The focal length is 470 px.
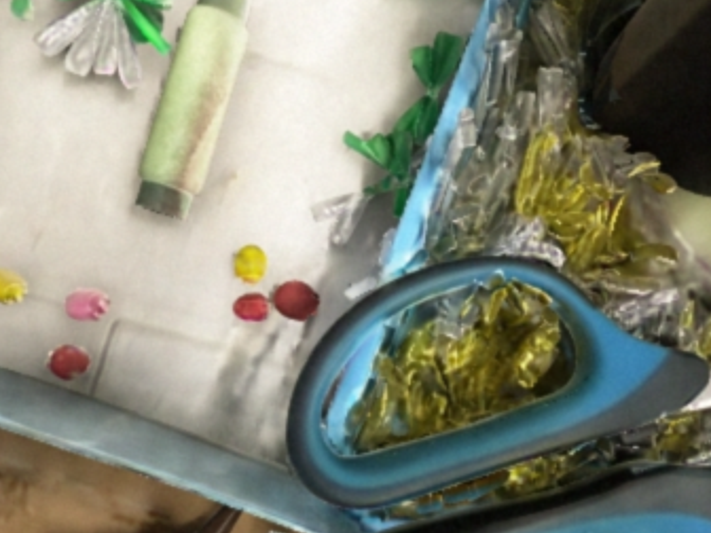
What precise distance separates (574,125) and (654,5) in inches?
1.06

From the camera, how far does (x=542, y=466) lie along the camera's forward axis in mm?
96

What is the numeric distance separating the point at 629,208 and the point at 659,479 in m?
0.059

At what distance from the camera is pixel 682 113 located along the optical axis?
0.297 ft

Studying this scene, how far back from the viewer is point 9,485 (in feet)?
0.386

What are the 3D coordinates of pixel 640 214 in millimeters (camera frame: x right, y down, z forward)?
(67, -12, 108)

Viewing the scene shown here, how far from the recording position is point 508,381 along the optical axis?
0.370 ft

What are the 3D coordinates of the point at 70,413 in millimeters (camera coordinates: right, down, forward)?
(-66, 34, 111)

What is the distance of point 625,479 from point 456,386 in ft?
0.132

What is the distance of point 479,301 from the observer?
0.111 m

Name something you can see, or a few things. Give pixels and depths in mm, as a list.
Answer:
- blue scissors (640, 519): 91 mm
- light green tube (187, 108): 119 mm

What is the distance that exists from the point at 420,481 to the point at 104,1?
13.4 cm

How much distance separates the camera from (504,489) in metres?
0.099

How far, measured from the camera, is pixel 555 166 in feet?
0.358

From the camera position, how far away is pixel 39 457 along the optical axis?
0.118 meters
